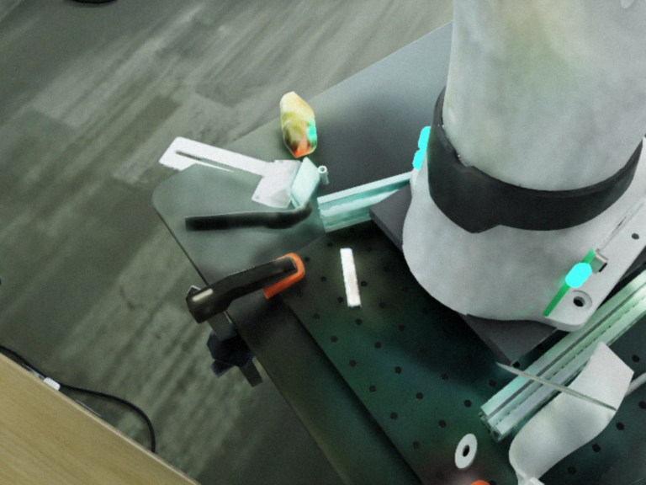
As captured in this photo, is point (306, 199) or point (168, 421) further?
point (168, 421)

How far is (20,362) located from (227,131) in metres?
0.834

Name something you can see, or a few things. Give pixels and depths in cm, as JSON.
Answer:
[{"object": "white strip", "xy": [352, 286], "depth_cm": 44.2}, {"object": "pale flat plate", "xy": [277, 194], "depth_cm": 51.6}, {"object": "white ring", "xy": [465, 442], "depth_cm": 36.8}, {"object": "pale green block", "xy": [304, 177], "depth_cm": 50.2}]

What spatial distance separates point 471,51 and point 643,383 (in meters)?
0.299

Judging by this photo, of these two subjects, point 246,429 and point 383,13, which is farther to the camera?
point 383,13

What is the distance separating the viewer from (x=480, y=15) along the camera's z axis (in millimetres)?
219

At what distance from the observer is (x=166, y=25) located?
6.150 ft

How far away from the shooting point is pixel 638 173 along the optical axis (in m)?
0.340

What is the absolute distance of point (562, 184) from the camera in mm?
270

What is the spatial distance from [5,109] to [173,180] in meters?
1.499

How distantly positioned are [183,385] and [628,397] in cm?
96.9

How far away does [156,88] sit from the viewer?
1695 millimetres

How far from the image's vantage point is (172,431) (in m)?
1.104

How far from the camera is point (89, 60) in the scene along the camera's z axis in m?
1.797

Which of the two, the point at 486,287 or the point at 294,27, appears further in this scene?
the point at 294,27

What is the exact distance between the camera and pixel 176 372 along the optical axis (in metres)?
1.174

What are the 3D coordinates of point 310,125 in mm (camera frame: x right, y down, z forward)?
(-12, -119, 521)

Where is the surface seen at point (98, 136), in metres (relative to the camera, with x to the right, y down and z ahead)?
(-0.698, -0.329, 1.593)
